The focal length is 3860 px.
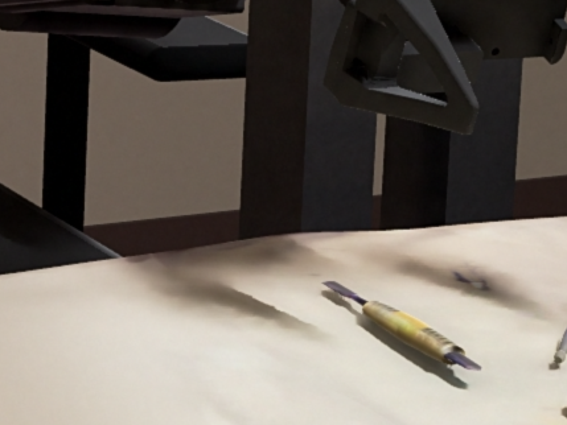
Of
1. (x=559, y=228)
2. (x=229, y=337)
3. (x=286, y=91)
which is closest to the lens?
(x=229, y=337)

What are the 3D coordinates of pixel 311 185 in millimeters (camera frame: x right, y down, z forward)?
(16, -15, 2173)

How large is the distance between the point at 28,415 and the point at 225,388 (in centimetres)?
8.9

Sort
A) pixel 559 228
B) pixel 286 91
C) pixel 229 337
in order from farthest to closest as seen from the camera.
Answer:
pixel 286 91 > pixel 559 228 > pixel 229 337

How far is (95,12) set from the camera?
1.950 m

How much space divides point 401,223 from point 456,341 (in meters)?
0.665

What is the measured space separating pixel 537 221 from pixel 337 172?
37.2cm

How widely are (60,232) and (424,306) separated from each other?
48.84 inches

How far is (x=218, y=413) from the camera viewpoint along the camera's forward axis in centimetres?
148.3

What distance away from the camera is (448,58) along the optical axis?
5.196ft

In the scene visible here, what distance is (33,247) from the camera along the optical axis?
2.827 meters

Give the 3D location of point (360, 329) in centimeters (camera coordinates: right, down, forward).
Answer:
(3.2, 4.9, 161.4)

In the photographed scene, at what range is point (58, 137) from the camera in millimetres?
2962

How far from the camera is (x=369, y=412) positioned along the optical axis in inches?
58.84

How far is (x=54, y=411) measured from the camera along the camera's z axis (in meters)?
1.475

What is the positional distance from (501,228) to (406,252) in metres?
0.071

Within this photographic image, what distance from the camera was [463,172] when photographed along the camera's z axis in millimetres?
2218

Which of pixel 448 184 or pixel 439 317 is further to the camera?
pixel 448 184

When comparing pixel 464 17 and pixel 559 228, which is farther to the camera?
pixel 559 228

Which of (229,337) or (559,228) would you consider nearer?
(229,337)

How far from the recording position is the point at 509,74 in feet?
7.276

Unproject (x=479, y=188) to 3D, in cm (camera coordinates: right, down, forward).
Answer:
(11.3, -1.4, 222.6)

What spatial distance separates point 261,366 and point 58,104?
1.424 meters
